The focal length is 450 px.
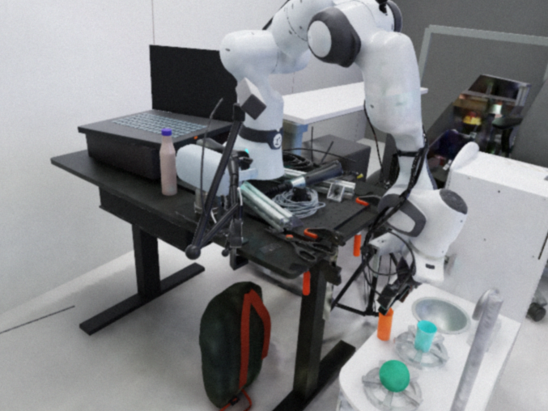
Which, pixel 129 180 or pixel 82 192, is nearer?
pixel 129 180

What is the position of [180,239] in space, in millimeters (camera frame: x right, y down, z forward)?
(-278, 104, 1366)

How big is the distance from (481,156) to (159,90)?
1.14m

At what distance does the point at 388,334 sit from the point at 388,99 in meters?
0.62

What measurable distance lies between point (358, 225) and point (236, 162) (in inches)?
16.88

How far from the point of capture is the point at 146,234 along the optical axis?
1.82 meters

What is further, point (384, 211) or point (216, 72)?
point (216, 72)

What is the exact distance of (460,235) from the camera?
130.7cm

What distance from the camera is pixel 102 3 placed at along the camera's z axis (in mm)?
1802

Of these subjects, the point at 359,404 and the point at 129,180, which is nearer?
the point at 359,404

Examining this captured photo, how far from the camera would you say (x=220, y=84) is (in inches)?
60.94

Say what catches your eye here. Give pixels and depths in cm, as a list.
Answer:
- green ball (389,377): 97.8 cm
- black cylinder (316,174): 130.6 cm
- rucksack (239,336): 140.2 cm
- grey sink bowl (448,317): 133.5 cm
- teal cup (424,331): 114.3 cm

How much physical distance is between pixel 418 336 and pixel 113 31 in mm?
1635

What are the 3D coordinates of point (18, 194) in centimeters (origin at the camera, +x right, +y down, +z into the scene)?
(-96.8, -4.0, 174.9)

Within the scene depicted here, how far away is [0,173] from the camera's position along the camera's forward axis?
5.482 ft

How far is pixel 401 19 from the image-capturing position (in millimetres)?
938

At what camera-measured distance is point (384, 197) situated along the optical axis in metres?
0.99

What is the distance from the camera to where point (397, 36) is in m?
0.85
